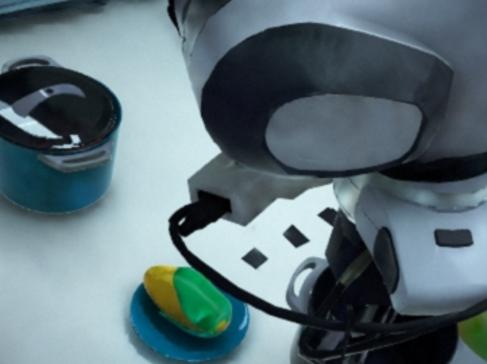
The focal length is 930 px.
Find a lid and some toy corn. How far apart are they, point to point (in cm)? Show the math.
Lid: at (77, 113), depth ≈ 79.1 cm
Toy corn: at (196, 293), depth ≈ 74.5 cm
Gap in the image plane ≈ 18.3 cm
Depth gap = 79.1 - 74.5 = 4.6 cm
Distance = √(gap in the image plane² + depth gap²) = √(18.3² + 4.6²) = 18.9 cm
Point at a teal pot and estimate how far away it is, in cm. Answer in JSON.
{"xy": [49, 190], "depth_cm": 79.7}
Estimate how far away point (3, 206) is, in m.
0.82
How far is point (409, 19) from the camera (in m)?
0.39
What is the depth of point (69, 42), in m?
1.01
